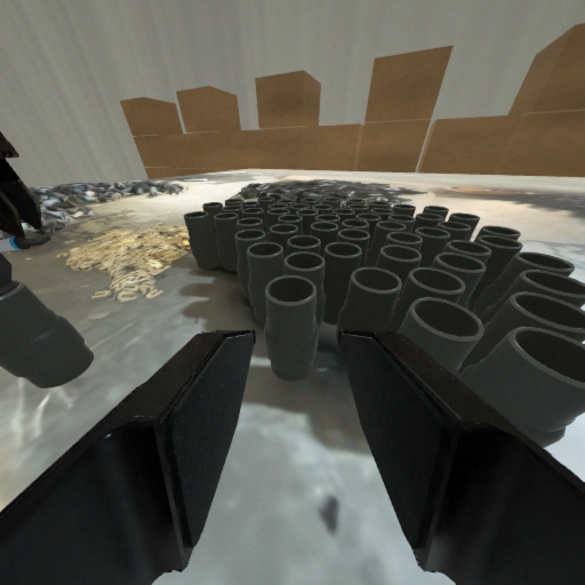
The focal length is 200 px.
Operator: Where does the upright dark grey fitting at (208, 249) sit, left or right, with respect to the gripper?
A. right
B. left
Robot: B.
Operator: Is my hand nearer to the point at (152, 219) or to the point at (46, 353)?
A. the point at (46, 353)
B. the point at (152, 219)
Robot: A.
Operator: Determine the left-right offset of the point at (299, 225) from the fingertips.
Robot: Right 0.2in
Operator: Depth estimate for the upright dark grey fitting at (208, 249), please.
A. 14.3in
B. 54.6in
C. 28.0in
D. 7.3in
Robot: D.
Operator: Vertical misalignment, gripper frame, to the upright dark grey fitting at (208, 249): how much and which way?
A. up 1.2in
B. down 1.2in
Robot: A.
